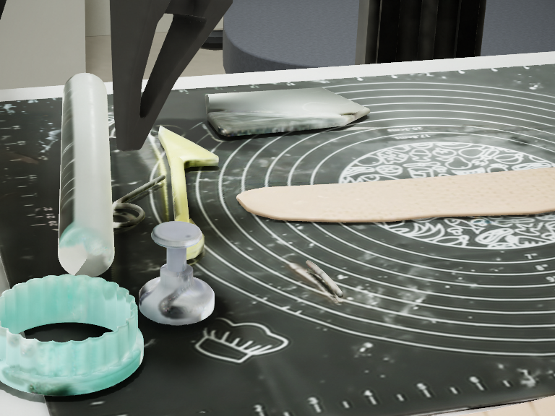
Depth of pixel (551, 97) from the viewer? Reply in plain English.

Estimated at 0.975 m.

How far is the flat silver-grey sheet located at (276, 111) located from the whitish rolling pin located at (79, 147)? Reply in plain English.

The distance is about 0.163 m.

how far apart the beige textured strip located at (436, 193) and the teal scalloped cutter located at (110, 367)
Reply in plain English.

Looks like 0.263 m.

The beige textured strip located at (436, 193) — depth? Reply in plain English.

About 0.815 m from the camera.

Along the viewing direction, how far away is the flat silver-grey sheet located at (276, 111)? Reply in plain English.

The flat silver-grey sheet located at (276, 111) sits about 0.909 m away.

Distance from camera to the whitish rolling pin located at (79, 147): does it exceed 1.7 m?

No.

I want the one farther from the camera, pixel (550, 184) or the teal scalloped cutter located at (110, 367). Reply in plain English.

Pixel (550, 184) is the more distant one.

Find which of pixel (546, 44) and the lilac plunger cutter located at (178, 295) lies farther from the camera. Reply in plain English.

The more distant is pixel (546, 44).

